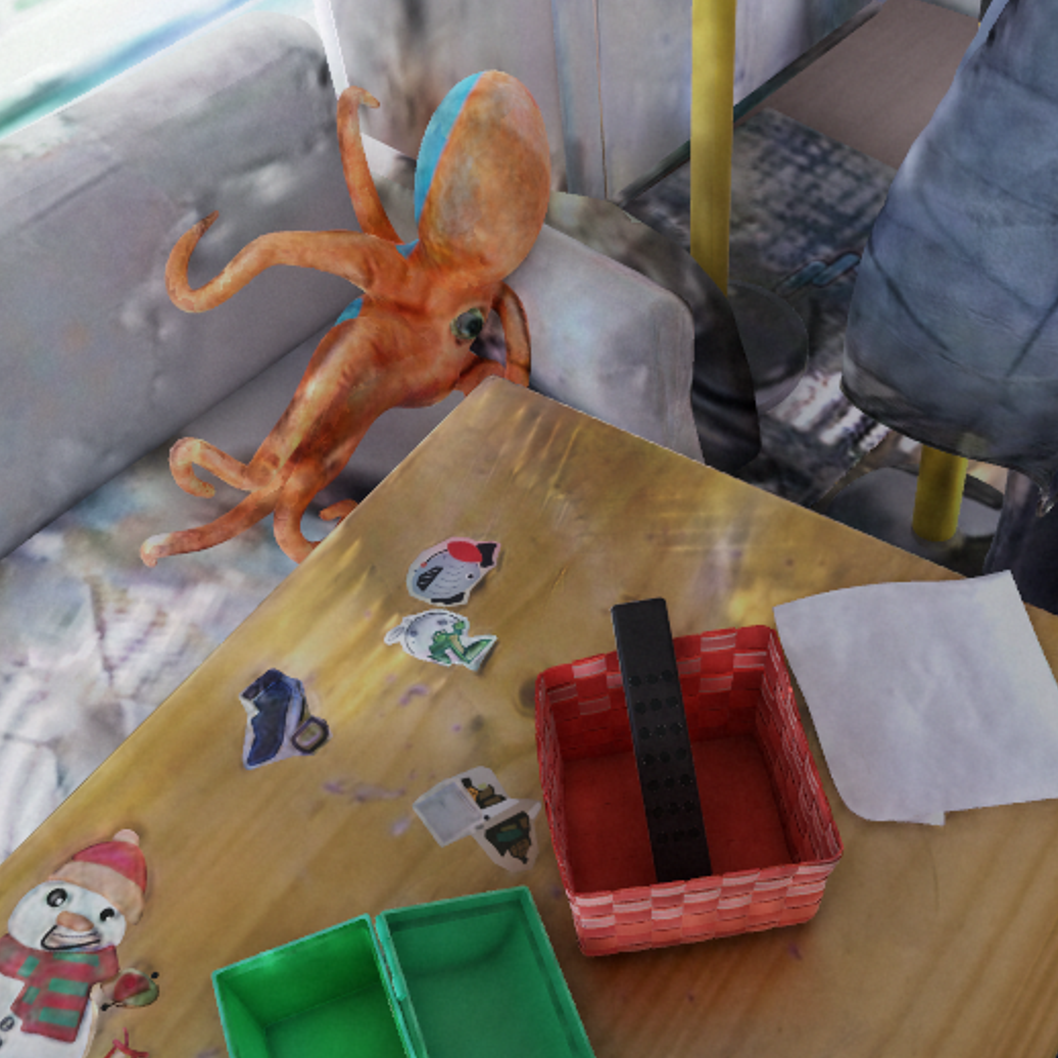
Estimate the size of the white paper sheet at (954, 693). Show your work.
Real size ≈ 13.7 cm
Opposite edges: (819, 740), (1047, 661)
Size in the image = √((1047 − 819)² + (740 − 661)²) = 241 px
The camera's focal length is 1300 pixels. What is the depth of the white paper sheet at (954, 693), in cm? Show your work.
Distance from the camera = focal length × real size ÷ size in the image = 1300 × 13.7 ÷ 241 = 73.9 cm
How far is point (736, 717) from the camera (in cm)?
70.0
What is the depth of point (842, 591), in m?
0.77
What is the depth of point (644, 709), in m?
0.64
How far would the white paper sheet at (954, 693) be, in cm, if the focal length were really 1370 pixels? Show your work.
Distance from the camera = focal length × real size ÷ size in the image = 1370 × 13.7 ÷ 241 = 77.9 cm
